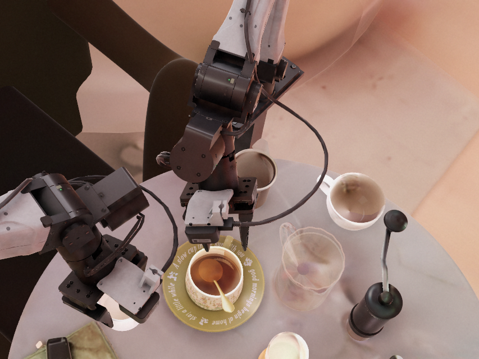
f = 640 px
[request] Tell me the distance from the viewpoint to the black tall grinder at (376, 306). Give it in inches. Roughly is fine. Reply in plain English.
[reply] Its depth is about 37 inches.
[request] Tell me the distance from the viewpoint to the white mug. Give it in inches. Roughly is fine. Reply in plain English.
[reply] Its depth is about 46 inches.
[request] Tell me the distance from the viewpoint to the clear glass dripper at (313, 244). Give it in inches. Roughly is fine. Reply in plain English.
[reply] Its depth is about 40 inches.
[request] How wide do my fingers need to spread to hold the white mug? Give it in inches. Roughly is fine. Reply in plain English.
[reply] I'd say 4 inches.
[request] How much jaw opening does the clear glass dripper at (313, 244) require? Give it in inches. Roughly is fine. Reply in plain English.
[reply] That'd be about 4 inches.
